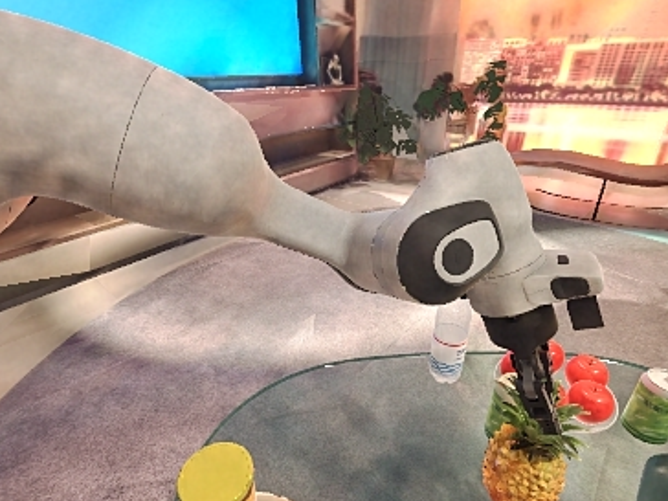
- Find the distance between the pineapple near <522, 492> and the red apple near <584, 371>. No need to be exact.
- 0.31 m
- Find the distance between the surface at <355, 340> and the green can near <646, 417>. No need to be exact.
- 0.99 m
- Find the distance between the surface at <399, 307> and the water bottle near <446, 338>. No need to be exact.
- 1.02 m
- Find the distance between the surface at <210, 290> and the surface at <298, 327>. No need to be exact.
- 0.57 m
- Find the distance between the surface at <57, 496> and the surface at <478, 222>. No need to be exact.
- 1.20 m
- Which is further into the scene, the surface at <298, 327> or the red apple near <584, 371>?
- the surface at <298, 327>
